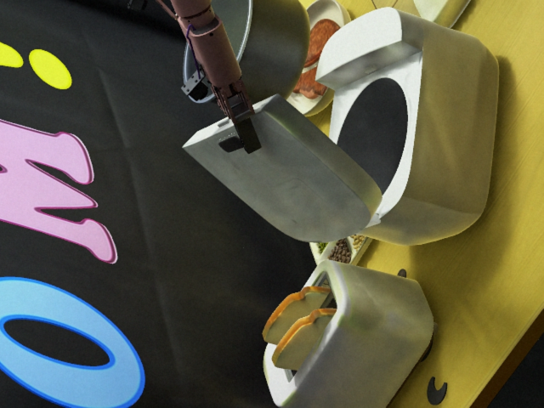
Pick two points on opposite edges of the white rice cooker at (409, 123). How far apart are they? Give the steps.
True size ≈ 39.4 cm
Edges: (271, 223), (497, 61)
Size in pixels = √((497 - 271)² + (223 - 61)²) = 278 px
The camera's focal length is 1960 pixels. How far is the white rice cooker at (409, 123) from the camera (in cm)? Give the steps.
Distance = focal length · true size / size in pixels = 1960 · 39.4 / 278 = 277.8 cm
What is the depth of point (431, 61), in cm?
271.5
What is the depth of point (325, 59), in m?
2.883
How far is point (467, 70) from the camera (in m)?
2.743
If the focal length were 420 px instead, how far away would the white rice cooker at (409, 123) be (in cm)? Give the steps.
Distance = focal length · true size / size in pixels = 420 · 39.4 / 278 = 59.5 cm
